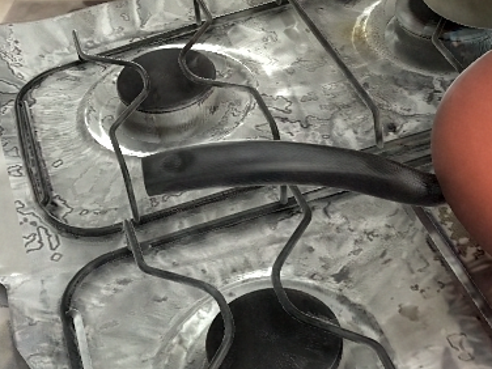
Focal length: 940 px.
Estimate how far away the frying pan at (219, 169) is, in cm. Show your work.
Actual span: about 14.9 cm
Edge pixels: (141, 165), (436, 177)
Apparent span = sqrt((436 - 141)^2 + (177 - 165)^2) = 295 px
Depth = focal length * actual span / apparent span = 940 * 14.9 / 295 = 47.5 cm
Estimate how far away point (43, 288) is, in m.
0.549
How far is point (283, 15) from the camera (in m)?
0.732
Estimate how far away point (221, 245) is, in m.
0.561
